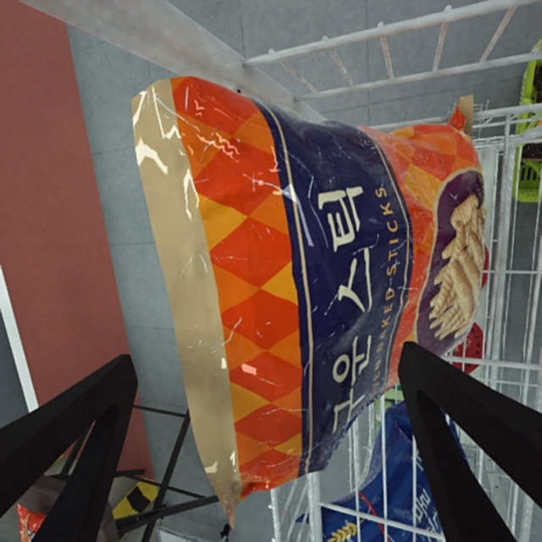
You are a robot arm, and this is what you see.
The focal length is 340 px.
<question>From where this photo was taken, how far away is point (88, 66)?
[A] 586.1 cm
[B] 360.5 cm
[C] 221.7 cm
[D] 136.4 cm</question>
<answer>D</answer>
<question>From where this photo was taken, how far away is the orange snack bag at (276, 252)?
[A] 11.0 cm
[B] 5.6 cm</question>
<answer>A</answer>
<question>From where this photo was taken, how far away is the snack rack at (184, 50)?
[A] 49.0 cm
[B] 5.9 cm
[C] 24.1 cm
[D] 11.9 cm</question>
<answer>D</answer>
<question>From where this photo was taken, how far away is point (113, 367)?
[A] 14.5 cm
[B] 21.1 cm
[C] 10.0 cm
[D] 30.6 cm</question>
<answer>C</answer>
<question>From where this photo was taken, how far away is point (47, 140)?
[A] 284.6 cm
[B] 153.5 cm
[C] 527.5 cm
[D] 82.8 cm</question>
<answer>B</answer>
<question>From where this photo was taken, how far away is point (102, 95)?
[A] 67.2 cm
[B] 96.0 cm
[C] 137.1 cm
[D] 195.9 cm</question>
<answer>C</answer>
